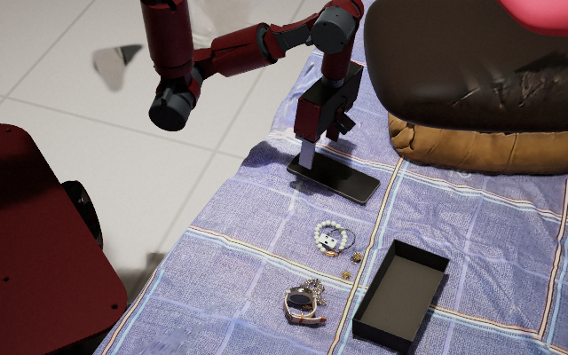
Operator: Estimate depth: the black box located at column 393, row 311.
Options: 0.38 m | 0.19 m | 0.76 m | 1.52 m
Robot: 1.52 m
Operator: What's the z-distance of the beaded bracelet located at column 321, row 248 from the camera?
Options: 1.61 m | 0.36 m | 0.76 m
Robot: 1.61 m
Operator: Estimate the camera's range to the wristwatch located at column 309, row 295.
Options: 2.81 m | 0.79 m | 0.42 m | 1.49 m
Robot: 1.49 m
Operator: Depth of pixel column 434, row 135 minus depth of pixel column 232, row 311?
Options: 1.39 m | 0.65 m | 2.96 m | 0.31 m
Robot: 0.31 m
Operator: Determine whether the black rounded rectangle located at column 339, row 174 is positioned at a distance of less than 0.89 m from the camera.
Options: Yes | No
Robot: No
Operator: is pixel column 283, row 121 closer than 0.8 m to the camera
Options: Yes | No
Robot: No
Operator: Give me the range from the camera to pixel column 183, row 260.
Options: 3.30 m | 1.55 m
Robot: 1.55 m
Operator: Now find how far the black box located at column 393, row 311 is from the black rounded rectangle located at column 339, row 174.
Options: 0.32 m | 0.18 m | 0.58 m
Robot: 0.32 m
